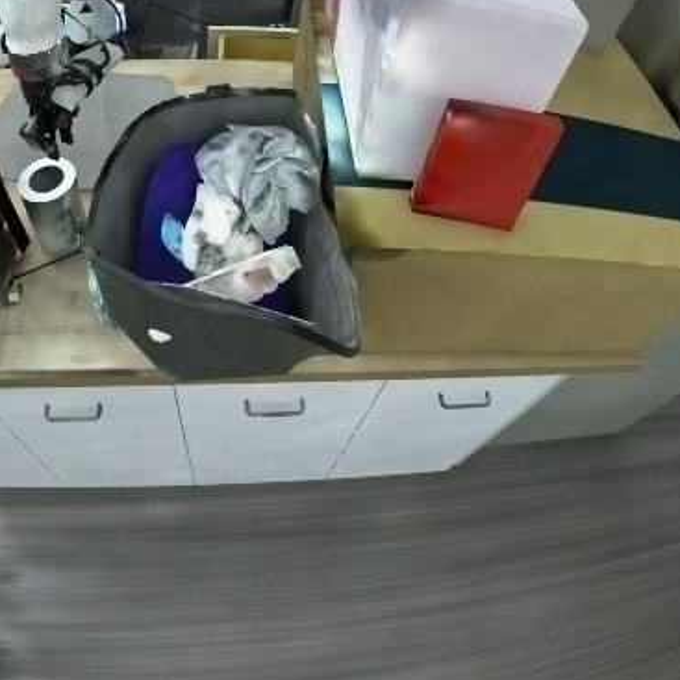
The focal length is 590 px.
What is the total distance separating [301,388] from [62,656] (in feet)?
3.678

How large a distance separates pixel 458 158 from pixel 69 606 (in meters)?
1.547

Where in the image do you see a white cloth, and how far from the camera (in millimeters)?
[204,221], 763 millimeters

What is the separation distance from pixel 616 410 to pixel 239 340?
1.465 m

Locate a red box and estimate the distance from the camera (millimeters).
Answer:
[499, 160], 607 millimeters

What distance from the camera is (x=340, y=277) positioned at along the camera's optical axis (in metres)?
0.700

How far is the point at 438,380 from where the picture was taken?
107.5cm

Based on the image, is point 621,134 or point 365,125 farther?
point 621,134

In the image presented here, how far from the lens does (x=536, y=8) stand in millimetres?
493

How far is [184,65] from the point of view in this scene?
1.260m

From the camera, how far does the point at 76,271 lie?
0.963 metres

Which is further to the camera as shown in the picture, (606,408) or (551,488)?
(551,488)

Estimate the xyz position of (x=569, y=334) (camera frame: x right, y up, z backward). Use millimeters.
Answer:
(404, 12, -987)

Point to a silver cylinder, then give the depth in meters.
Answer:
(45, 206), 0.849 meters

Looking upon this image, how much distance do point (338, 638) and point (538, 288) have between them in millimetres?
1217

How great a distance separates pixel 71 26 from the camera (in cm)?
133.0

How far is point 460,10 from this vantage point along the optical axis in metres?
0.488

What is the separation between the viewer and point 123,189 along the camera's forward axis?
766 mm

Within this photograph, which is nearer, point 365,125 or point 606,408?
point 365,125

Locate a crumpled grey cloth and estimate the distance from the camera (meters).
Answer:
(260,158), 0.778 meters

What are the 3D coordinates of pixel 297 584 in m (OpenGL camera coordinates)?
(-0.125, -0.704, -1.601)
